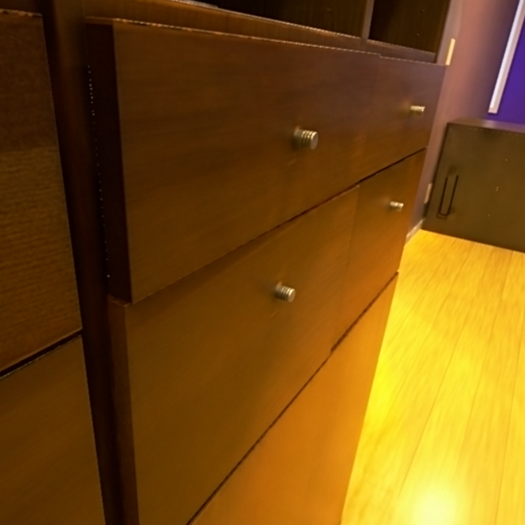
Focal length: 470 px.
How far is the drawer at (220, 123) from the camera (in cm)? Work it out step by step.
True size ~ 12.2 cm
Opposite edges: (201, 266), (232, 34)
Size in pixels = sqrt((232 - 201)**2 + (266 - 34)**2) = 234 px
Depth = focal length * true size / size in pixels = 470 * 12.2 / 234 = 24.5 cm
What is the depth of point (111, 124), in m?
0.194
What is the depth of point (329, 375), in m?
0.645
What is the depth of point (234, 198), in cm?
28.8
